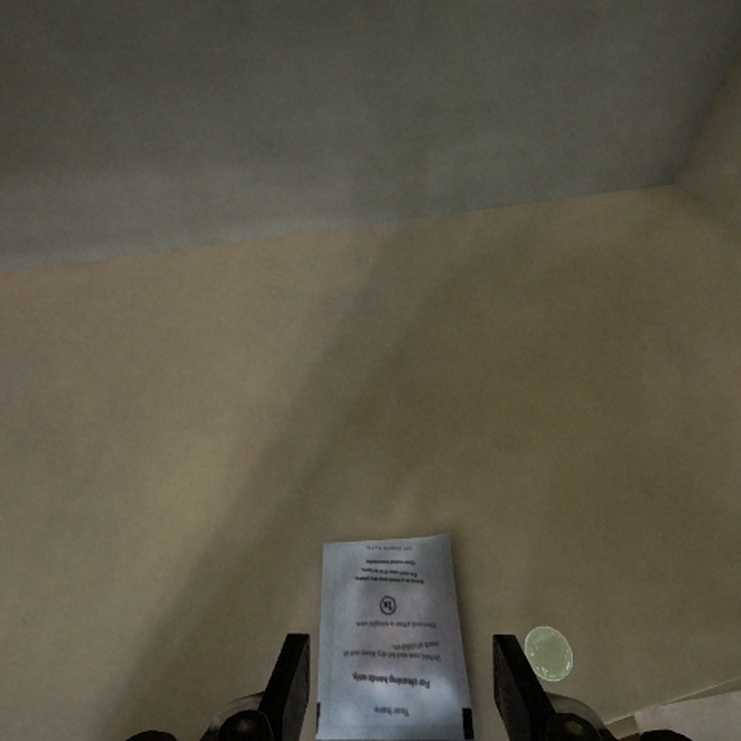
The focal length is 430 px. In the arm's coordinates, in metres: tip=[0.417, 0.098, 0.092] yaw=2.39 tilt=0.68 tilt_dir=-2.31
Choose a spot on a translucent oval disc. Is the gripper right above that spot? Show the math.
Translucent oval disc: at (541, 647)
Going straight down, the gripper lands at: (399, 669)
Offset right in the image ≈ 0.060 m
Offset up in the image ≈ 0.008 m
Image right, in the arm's axes = (cos(yaw), sin(yaw)) = (cos(2.39), sin(2.39)) = (-0.731, 0.683)
Image up, in the arm's axes = (-sin(yaw), cos(yaw)) = (-0.683, -0.731)
Move = offset right · image right + offset up · image up = 0.060 · (-0.731, 0.683) + 0.008 · (-0.683, -0.731) = (-0.049, 0.035) m
New position = tip + move = (0.417, 0.098) + (-0.049, 0.035) = (0.368, 0.133) m
Distance to move = √((-0.049)² + 0.035²) = 0.060 m
Lined up (within 0.02 m)? 0.060 ≥ 0.02, so no
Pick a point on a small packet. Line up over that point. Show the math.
Small packet: at (368, 686)
Going straight down, the gripper lands at: (399, 669)
Offset right in the image ≈ -0.013 m
Offset up in the image ≈ -0.005 m
Image right, in the arm's axes = (cos(yaw), sin(yaw)) = (cos(2.39), sin(2.39)) = (-0.731, 0.683)
Image up, in the arm's axes = (-sin(yaw), cos(yaw)) = (-0.683, -0.731)
Move = offset right · image right + offset up · image up = -0.013 · (-0.731, 0.683) + (-0.005) · (-0.683, -0.731) = (0.013, -0.005) m
New position = tip + move = (0.417, 0.098) + (0.013, -0.005) = (0.430, 0.093) m
Distance to move = √(0.013² + (-0.005)²) = 0.014 m
Lined up to begin with (within 0.02 m)? 0.014 < 0.02, so yes
